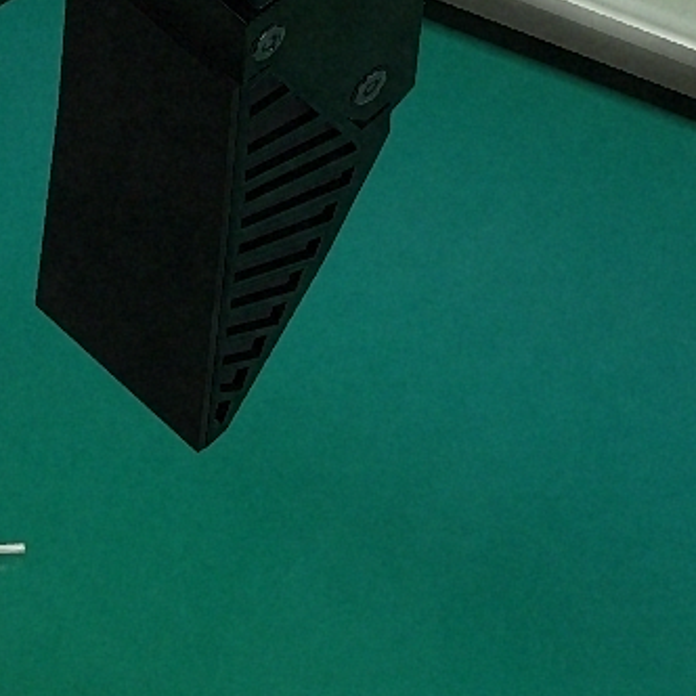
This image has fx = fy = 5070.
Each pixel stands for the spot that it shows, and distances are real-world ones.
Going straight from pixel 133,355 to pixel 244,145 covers 4.8cm.
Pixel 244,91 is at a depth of 51.6cm.
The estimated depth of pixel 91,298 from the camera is 56.5cm.
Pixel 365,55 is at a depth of 53.3cm.
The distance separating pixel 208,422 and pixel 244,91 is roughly 5.8cm.
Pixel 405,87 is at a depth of 54.5cm.
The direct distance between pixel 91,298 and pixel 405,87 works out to 4.6cm.
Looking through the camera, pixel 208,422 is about 56.3cm away.
